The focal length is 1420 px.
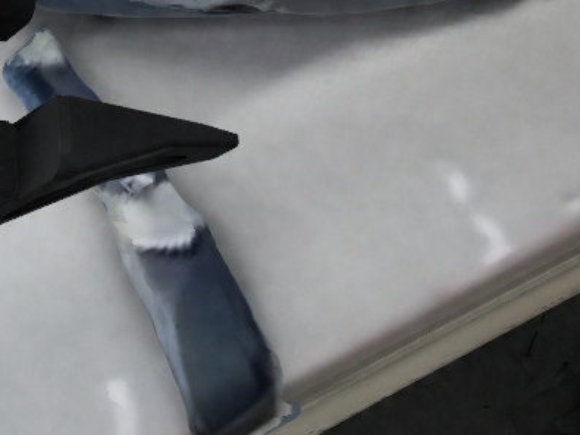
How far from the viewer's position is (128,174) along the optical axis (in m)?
0.40

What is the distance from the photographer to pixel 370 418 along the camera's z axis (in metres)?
1.16

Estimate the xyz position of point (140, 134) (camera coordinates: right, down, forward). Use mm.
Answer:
(-39, -21, 365)

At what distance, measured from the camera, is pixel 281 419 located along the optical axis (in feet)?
2.30

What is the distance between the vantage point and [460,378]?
1170 millimetres

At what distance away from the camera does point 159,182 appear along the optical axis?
687 mm

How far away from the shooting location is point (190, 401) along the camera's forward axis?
2.216 feet

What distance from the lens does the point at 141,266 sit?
68.2 cm

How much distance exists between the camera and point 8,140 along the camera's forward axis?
35.5 cm

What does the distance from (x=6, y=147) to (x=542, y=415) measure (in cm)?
88.2

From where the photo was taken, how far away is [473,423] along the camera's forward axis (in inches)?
45.86

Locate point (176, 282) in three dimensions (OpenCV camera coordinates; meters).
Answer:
(-0.054, 0.031, 0.674)

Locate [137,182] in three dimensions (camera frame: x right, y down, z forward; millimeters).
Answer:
(-72, -16, 666)
